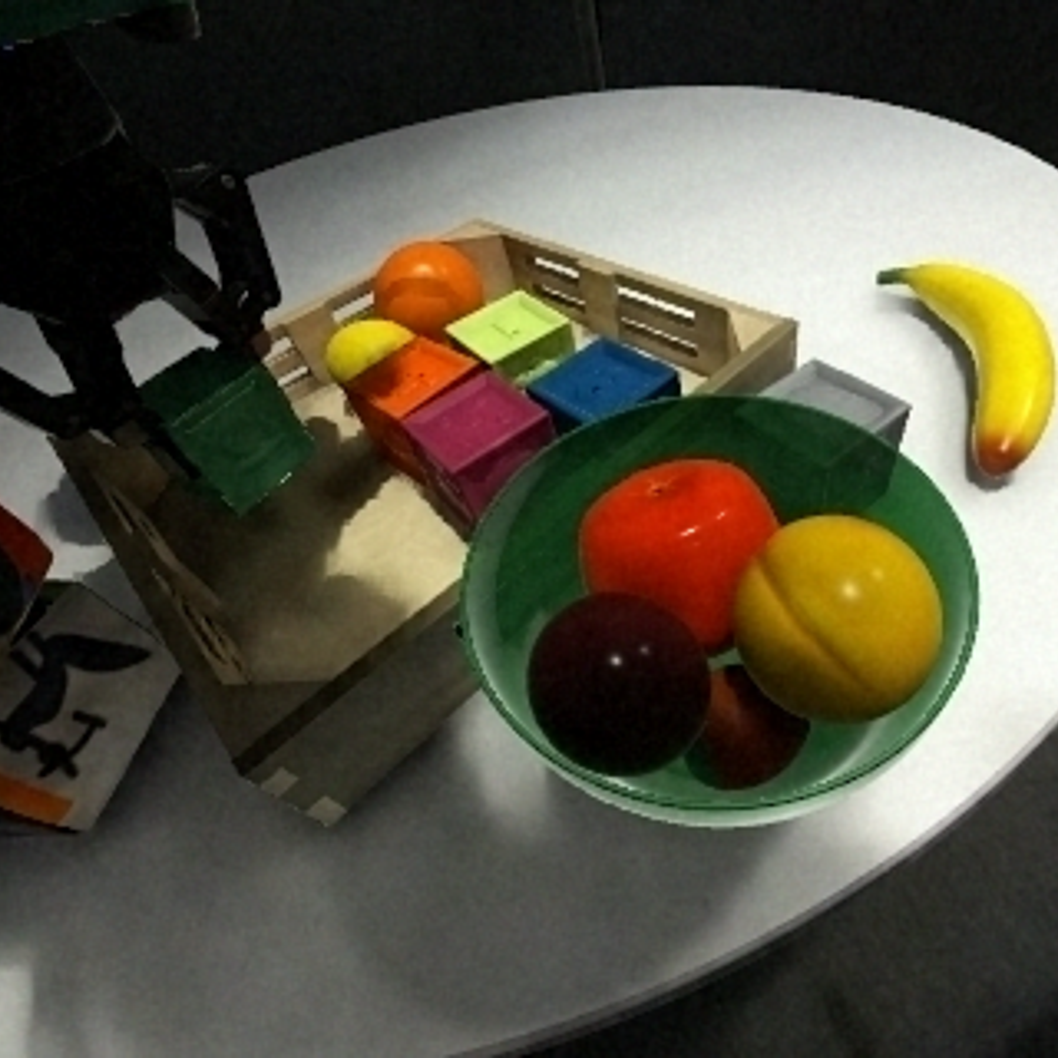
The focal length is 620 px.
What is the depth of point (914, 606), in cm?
16.0
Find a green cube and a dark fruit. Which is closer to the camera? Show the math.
Green cube: at (252, 414), depth ≈ 29.9 cm
Dark fruit: at (656, 682), depth ≈ 16.3 cm
Depths: 16.3 < 29.9
Closer to the camera: dark fruit
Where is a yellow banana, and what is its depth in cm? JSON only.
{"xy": [1006, 325], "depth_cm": 32.2}
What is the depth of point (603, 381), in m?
0.302
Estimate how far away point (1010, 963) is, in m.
0.751
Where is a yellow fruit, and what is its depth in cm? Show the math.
Location: (818, 606)
Endpoints: (730, 619), (941, 619)
Size in pixels = 941 − 730 = 211 px
True size ≈ 5.5 cm
Depth = focal length × true size ÷ size in pixels = 620 × 5.5 ÷ 211 = 16.2 cm
